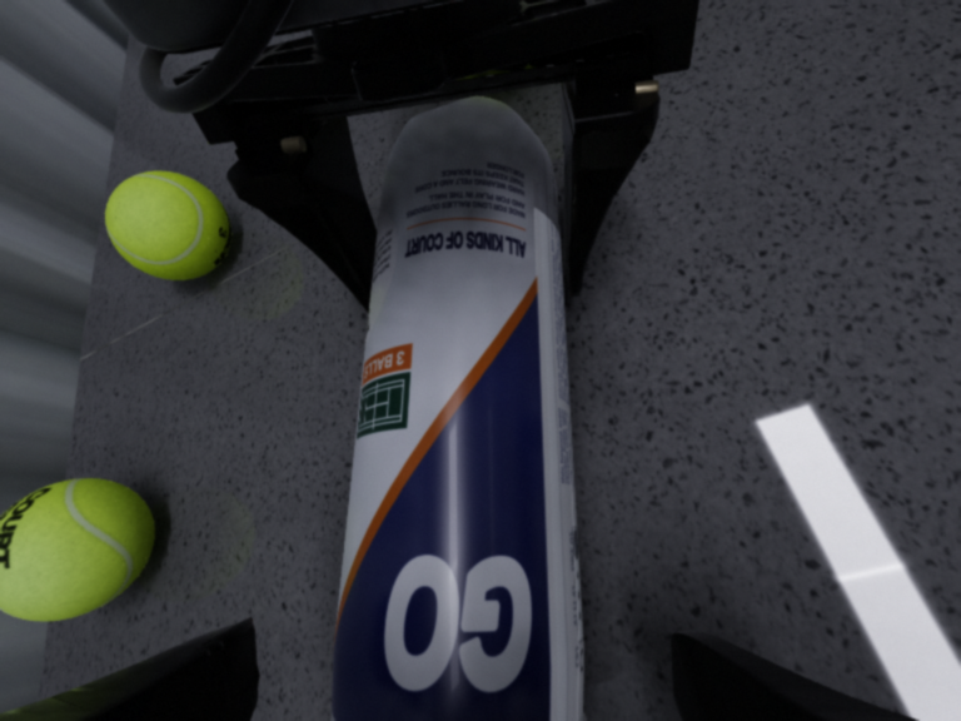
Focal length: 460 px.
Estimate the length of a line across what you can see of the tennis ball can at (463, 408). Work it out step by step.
Actual span ≈ 6.6 cm
Edge pixels: (359, 408), (570, 408)
Apparent span = 570 − 359 = 211 px
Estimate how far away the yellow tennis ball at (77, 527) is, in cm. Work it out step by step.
Actual span ≈ 6.5 cm
Edge pixels: (77, 478), (77, 615)
Apparent span = 615 − 478 = 137 px
Depth = focal length × actual span ÷ apparent span = 460 × 6.5 ÷ 137 = 21.8 cm
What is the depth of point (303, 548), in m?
0.220
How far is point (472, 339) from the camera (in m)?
0.135
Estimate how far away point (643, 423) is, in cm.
17.6
